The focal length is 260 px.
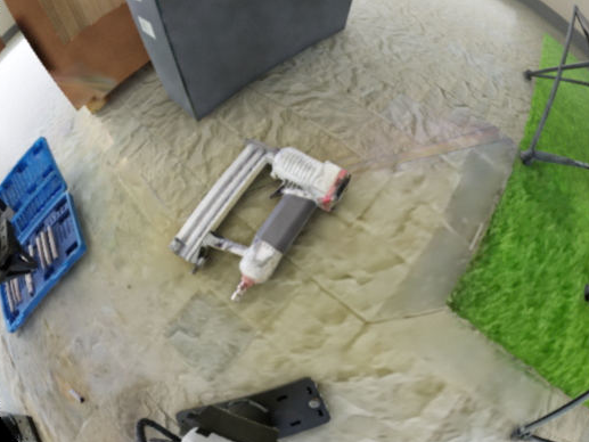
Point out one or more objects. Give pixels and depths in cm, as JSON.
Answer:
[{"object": "blue bit case", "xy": [35, 183], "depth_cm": 35.6}, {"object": "folding camp furniture", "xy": [588, 289], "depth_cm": 28.3}, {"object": "camping stool", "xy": [532, 153], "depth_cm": 37.5}, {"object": "nail gun", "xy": [275, 234], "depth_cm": 32.7}]

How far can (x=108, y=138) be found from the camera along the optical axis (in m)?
0.443

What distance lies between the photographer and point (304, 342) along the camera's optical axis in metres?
0.318

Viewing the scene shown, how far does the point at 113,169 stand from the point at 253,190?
0.952 feet

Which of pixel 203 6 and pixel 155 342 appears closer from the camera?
pixel 203 6

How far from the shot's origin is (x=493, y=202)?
0.377m

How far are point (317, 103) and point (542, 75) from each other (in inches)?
30.81

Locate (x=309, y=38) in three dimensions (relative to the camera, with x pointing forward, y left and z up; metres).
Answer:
(0.488, -0.024, 0.407)

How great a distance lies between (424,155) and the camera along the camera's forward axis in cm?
41.0

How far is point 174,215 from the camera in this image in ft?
1.250

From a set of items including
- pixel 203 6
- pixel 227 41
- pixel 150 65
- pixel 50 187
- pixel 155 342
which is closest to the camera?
pixel 203 6

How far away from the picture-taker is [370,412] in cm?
28.1

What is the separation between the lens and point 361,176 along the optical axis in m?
0.398

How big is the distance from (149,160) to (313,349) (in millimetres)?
408

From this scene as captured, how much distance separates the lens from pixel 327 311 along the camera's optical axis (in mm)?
333

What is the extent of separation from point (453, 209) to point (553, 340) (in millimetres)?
331

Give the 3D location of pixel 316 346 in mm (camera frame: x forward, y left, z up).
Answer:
(316, -25, -164)

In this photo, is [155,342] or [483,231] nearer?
[155,342]
